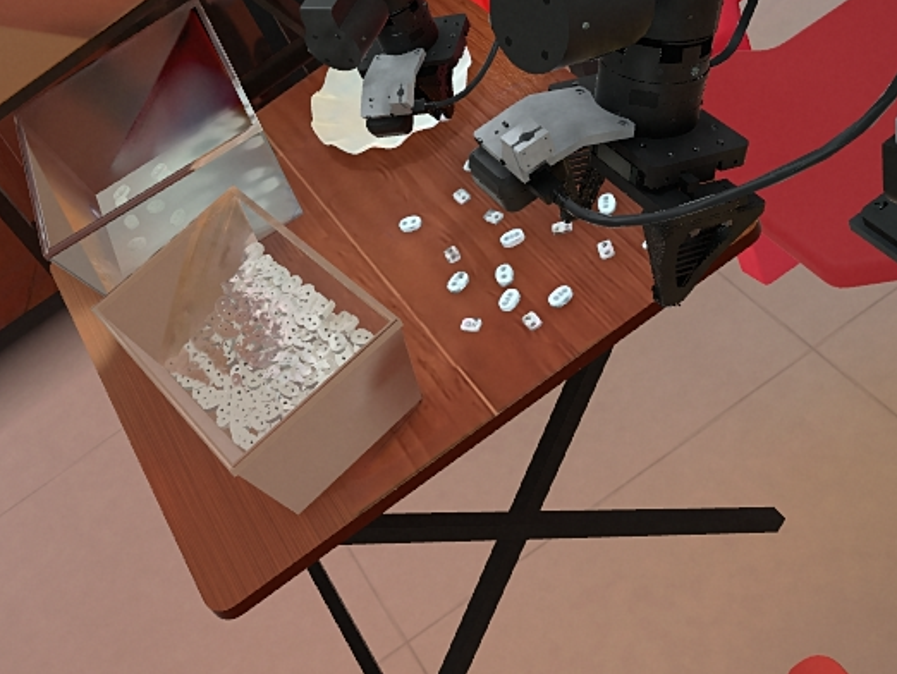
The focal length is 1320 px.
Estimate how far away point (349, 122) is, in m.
1.480
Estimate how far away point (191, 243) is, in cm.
132.6
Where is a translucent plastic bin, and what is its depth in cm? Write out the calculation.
Location: (313, 456)
Edges: (185, 419), (348, 278)
Apparent size = √((348 − 185)² + (419 − 278)²) = 216 px
Physical size ≈ 18.8 cm
Distance = focal length × physical size ÷ apparent size = 1320 × 18.8 ÷ 216 = 114.9 cm
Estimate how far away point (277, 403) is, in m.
1.229
